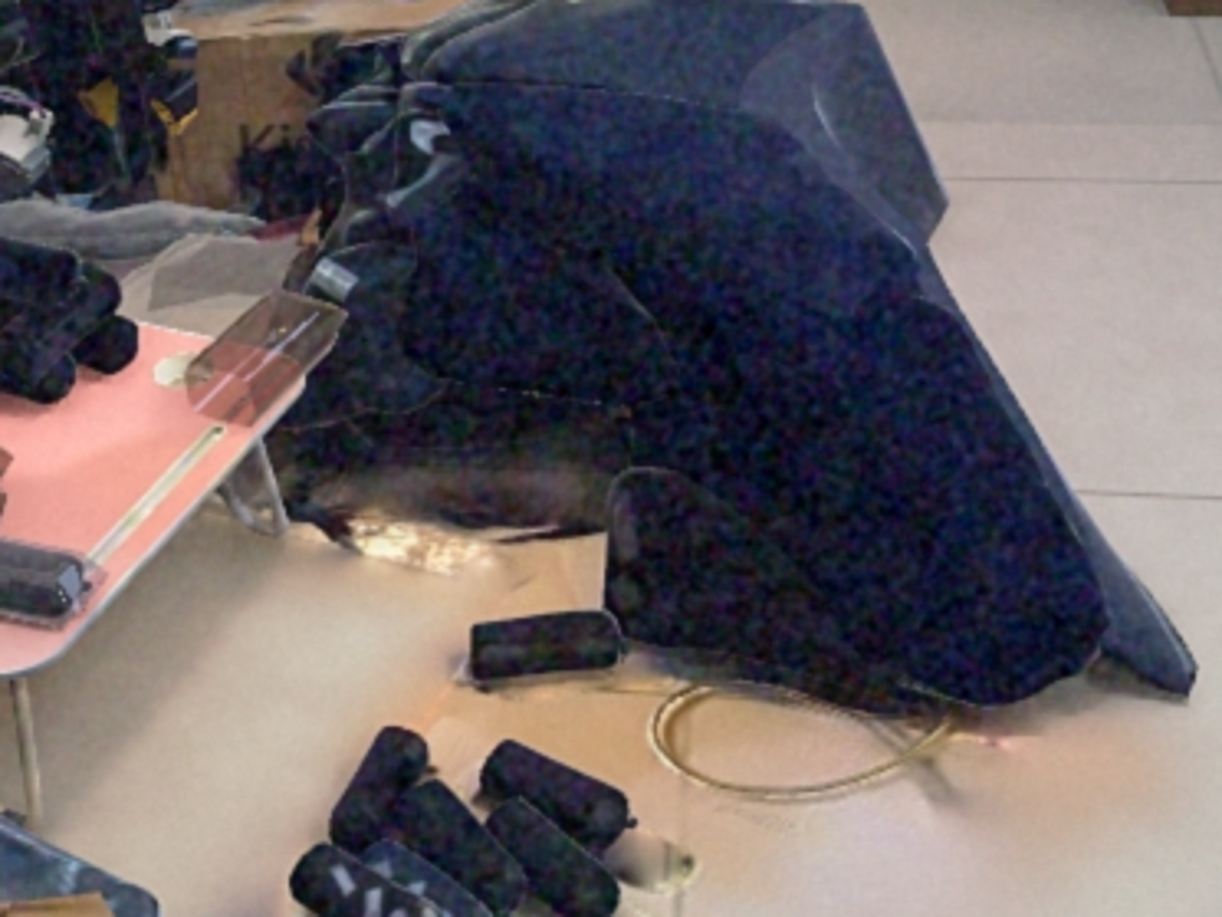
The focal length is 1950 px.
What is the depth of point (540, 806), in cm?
195.7
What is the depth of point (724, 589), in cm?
212.3
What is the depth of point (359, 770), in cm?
200.8
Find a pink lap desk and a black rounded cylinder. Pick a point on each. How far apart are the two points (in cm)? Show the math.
Pink lap desk: pixel (146, 481), depth ≈ 209.7 cm
Black rounded cylinder: pixel (520, 639), depth ≈ 215.0 cm
Offset in the image plane ≈ 44.4 cm
Depth offset = 215.0 - 209.7 = 5.3 cm
Straight-line distance = sqrt(offset in the image plane^2 + depth offset^2) = sqrt(44.4^2 + 5.3^2) = 44.7 cm
